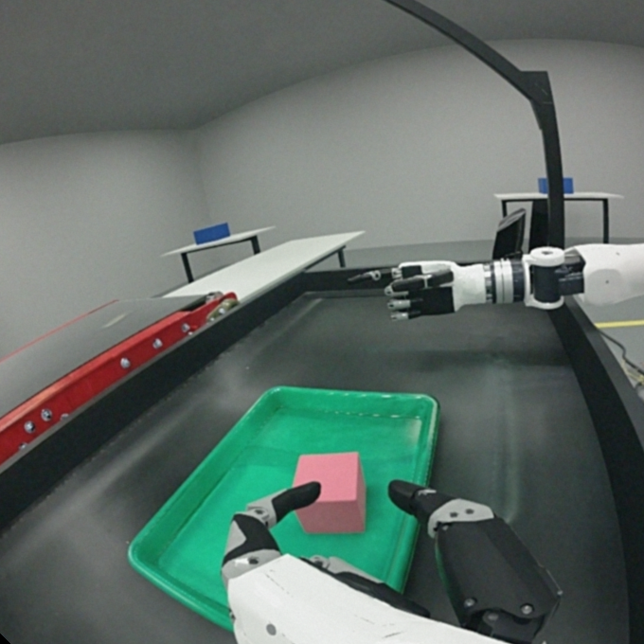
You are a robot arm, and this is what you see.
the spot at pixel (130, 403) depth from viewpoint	0.500 metres
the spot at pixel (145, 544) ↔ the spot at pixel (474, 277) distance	0.511 metres
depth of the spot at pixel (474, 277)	0.397 metres
